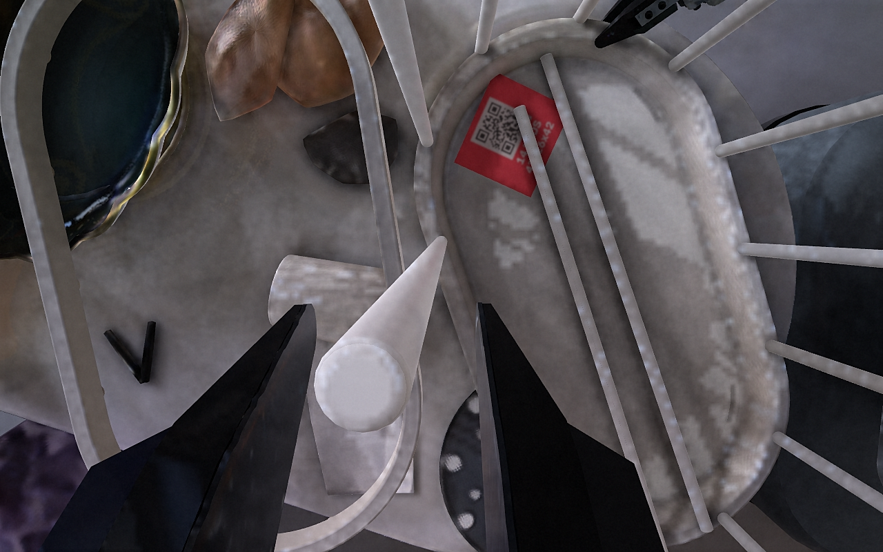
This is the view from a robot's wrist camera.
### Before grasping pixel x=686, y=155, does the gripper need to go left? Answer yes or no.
No

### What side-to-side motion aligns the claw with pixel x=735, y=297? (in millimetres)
Right: 248 mm

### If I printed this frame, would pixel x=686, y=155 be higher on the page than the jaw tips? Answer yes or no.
Yes

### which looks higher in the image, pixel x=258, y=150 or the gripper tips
Pixel x=258, y=150

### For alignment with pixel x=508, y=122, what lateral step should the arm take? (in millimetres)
Right: 61 mm

